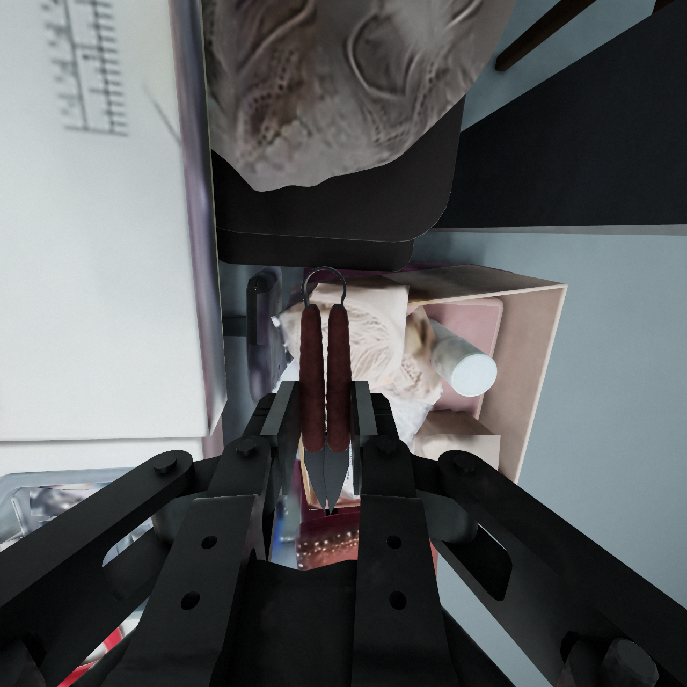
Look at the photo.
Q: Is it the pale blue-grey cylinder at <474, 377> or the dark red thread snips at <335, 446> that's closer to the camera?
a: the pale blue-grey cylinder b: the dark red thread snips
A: b
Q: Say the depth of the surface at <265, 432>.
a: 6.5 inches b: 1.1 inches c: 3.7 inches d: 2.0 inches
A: c
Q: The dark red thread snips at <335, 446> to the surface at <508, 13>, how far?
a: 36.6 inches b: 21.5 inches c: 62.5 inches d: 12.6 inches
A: d
